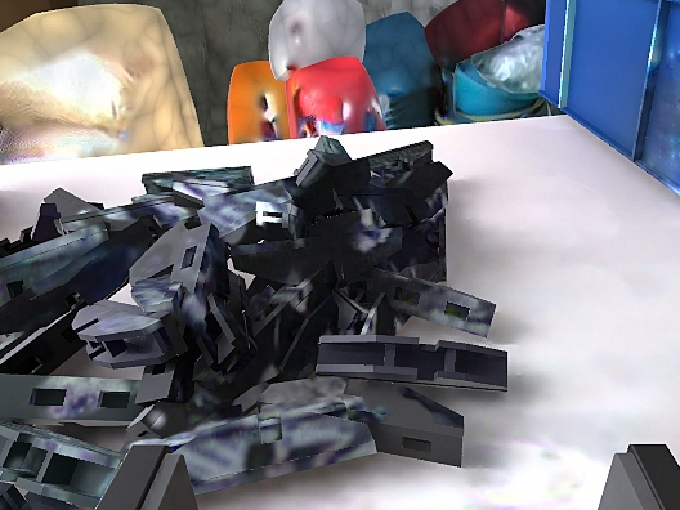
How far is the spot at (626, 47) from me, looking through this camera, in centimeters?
35.9 centimeters, roughly.
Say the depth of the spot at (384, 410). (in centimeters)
Maybe 18.6 centimeters.
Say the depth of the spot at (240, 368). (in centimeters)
Somewhere near 19.3 centimeters.
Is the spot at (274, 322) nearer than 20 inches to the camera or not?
Yes.
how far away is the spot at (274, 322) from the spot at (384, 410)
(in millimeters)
Close to 55 millimeters.
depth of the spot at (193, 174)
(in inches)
Around 15.0 inches.
